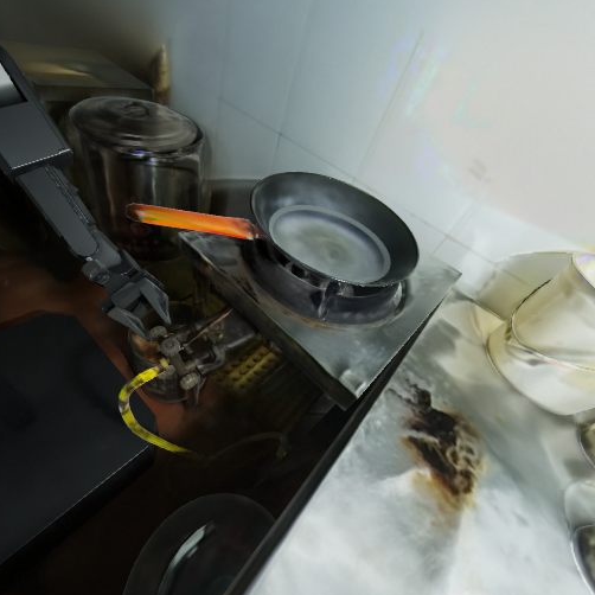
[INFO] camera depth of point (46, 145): 43.2 centimeters.
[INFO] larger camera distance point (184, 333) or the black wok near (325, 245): The black wok near (325, 245).
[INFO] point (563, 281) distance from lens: 55.3 centimeters.
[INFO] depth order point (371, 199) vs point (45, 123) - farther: Point (371, 199).
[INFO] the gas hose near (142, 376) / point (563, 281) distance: 73.7 centimeters.
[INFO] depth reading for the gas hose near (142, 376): 41.1 centimeters.
